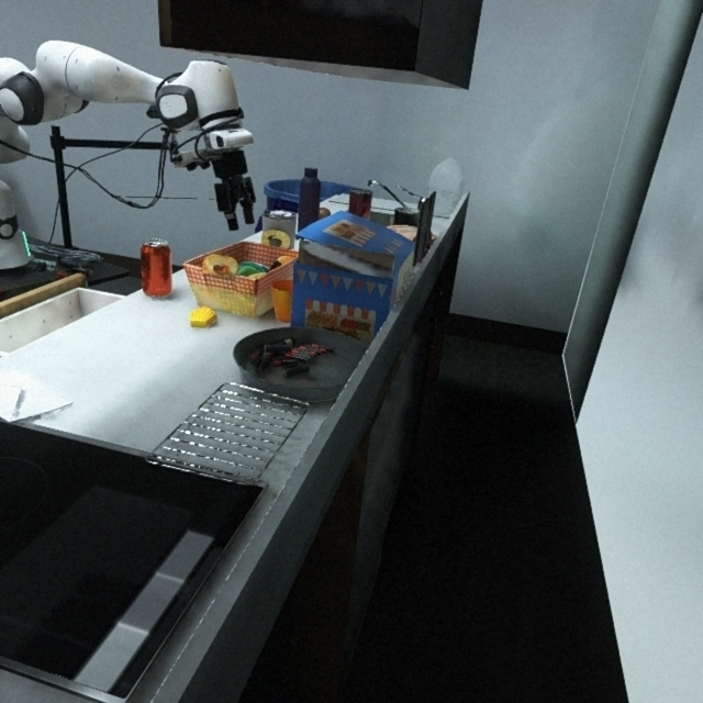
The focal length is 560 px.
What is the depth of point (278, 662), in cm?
95.1
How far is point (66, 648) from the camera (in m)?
0.48
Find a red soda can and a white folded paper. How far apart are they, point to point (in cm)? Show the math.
Red soda can: pixel (157, 260), depth ≈ 121.9 cm
White folded paper: pixel (38, 398), depth ≈ 84.0 cm
Gap across the image ≈ 27.3 cm
Depth gap = 121.9 - 84.0 = 37.9 cm
Distance = sqrt(gap across the image^2 + depth gap^2) = sqrt(27.3^2 + 37.9^2) = 46.7 cm
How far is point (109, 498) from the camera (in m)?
0.65
